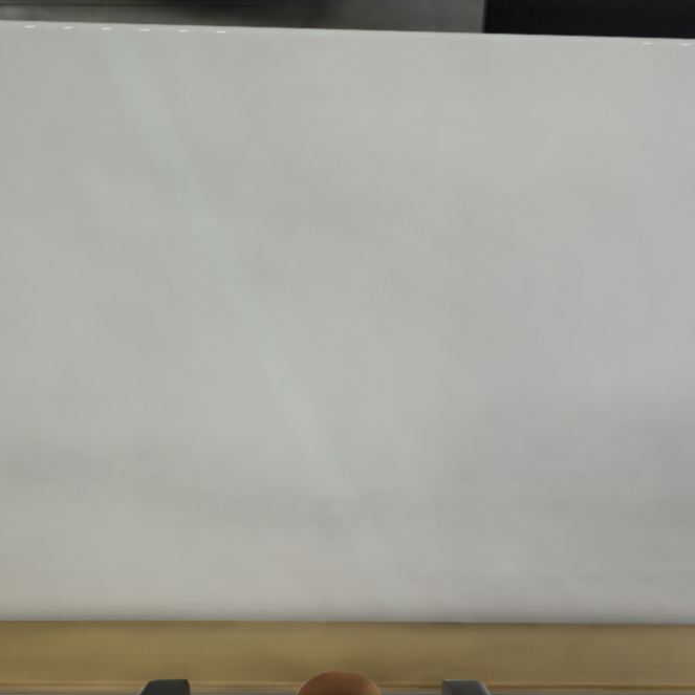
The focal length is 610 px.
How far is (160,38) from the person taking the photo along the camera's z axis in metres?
0.13

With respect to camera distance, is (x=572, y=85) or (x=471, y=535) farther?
(x=471, y=535)

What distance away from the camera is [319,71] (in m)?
0.13

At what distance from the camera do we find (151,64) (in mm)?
131

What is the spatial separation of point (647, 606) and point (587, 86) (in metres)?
0.13

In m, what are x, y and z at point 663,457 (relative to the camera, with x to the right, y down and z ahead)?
(0.078, 0.028, 0.153)

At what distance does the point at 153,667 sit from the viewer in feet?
0.47

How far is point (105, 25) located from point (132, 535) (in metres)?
0.12

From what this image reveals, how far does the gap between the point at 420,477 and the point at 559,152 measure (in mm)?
80

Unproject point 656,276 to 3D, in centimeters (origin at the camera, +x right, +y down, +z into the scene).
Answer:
(7.0, -1.6, 14.3)

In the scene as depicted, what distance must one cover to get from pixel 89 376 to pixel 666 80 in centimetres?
14.2

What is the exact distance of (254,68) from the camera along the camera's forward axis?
0.13 m

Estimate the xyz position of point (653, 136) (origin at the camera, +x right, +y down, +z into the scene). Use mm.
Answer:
(65, -44, 137)

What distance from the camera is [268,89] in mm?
132

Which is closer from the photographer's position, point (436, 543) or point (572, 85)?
point (572, 85)

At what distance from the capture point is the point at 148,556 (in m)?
0.15

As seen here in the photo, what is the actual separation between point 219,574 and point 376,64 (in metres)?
0.13

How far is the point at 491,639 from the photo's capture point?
0.505 ft

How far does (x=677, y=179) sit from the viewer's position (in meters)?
0.14

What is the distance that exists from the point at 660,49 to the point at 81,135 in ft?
0.40
